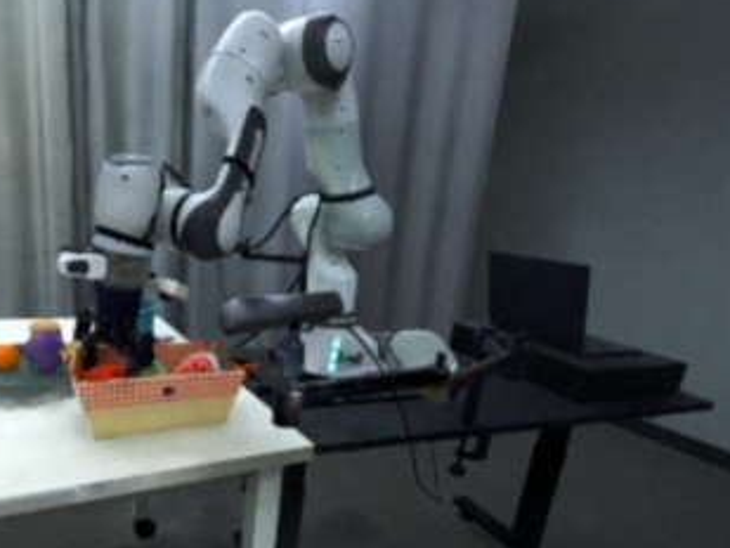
> Give an estimate of the distance between the open laptop computer at x=561, y=317 and the point at x=424, y=530.
approximately 3 feet
> Please give distance of the checkered basket at x=142, y=402 from the point at x=341, y=27.
approximately 2 feet
> whats closer to the camera the open laptop computer at x=561, y=317 or the checkered basket at x=142, y=402
the checkered basket
> Work out whether the point at x=43, y=213 or the point at x=341, y=27 is the more distant one.
the point at x=43, y=213
> how far away is the point at x=327, y=1 from the point at x=24, y=62
approximately 4 feet
> Which is at a greater distance from the camera, the point at x=24, y=62 or the point at x=424, y=530?
the point at x=424, y=530
